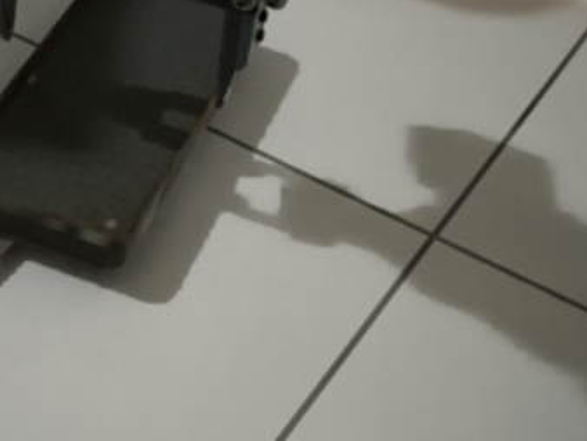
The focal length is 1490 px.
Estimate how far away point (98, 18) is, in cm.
70.8
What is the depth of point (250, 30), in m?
0.61
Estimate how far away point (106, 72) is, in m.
0.68
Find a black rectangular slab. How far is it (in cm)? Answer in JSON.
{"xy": [85, 98], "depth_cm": 66.6}
